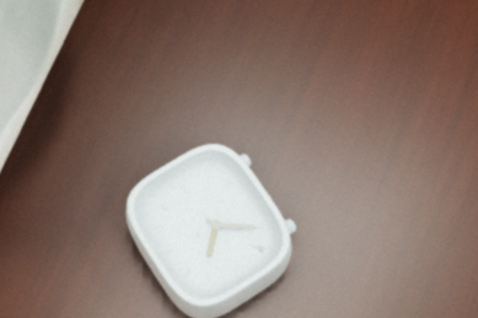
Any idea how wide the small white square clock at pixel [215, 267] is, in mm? around 82mm
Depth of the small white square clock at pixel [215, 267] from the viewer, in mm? around 516mm
